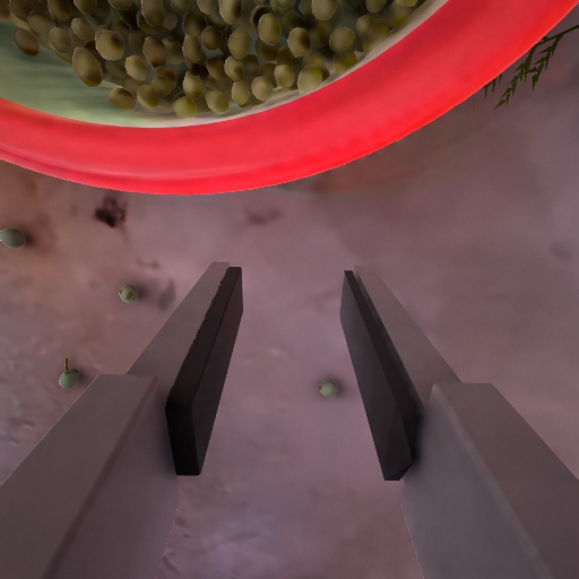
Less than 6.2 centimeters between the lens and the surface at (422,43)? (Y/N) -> N
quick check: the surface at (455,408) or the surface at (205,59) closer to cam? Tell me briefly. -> The surface at (455,408) is closer to the camera.
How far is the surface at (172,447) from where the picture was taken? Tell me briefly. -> The camera is 4.0 centimeters from the surface at (172,447).
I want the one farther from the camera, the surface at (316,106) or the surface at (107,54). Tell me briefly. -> the surface at (107,54)
